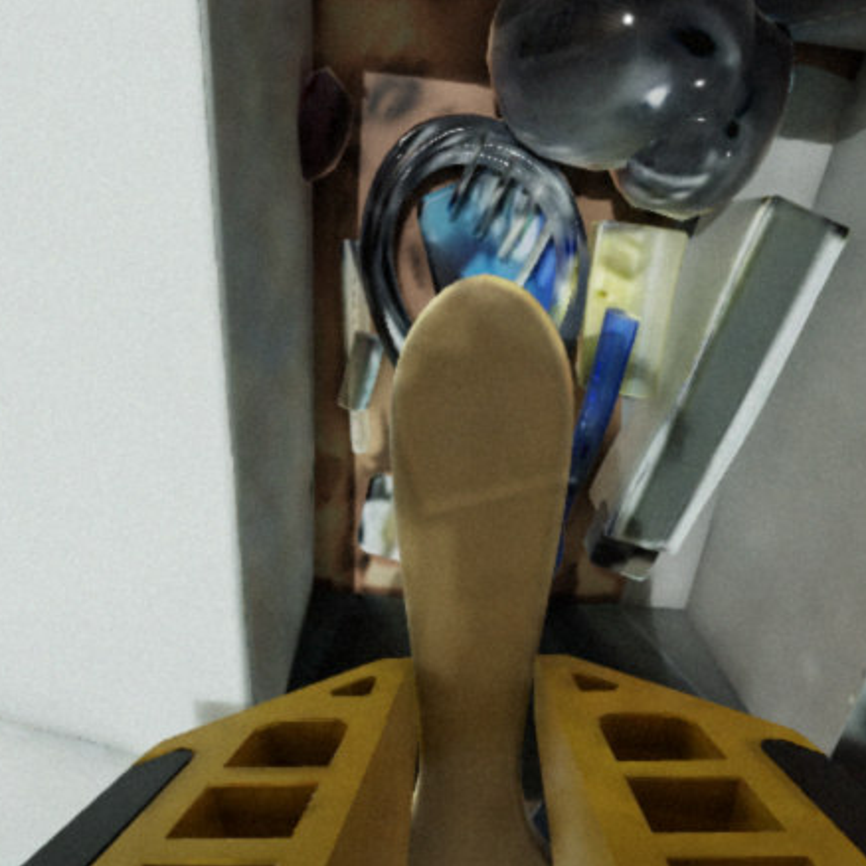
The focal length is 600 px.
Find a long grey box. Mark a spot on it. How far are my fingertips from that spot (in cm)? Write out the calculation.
Where the fingertips would meet: at (475, 684), depth: about 9.5 cm
Long grey box: at (726, 329), depth: about 19.7 cm
Ahead = object depth - fingertip depth = 19.7 - 9.5 = 10.2 cm
Right of the fingertips: about 8.5 cm
Down from the fingertips: about -8.1 cm
Straight-line distance = sqrt(ahead^2 + right^2 + down^2) = sqrt(10.2^2 + 8.5^2 + (-8.1)^2) = 15.6 cm
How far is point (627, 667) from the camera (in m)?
0.260
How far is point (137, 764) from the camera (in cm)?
6.3
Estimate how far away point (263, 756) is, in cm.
7.1
